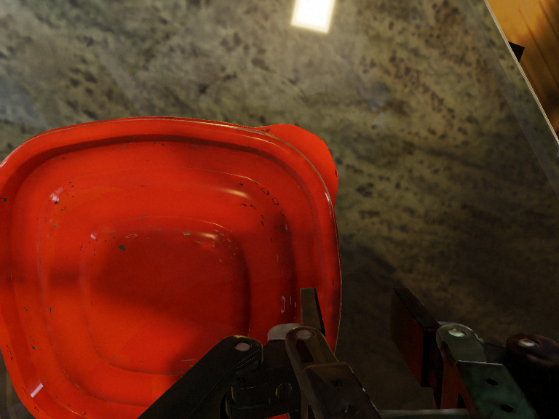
Operator: Horizontal and vertical move so the jaws point at the point at (78, 387), in centimetres? Number only. Positive means right and down.
Robot: -12.8, 4.7
Operator: How much do I need to move up or down, in my own frame, to center the gripper on the point at (25, 393), in centimetres? Number only. Use signs: + is down.
Robot: 4.5
Operator: Along the approach axis only, how far from the fingertips to the point at (78, 387), in centimetres? Number only.
Robot: 1.3
Operator: Whether the point at (25, 393) is to the gripper's right. Answer yes or no.
Robot: No.
Operator: What forward distance along the approach axis separates the fingertips from the point at (25, 393), in centimetres? Number only.
Robot: 0.7
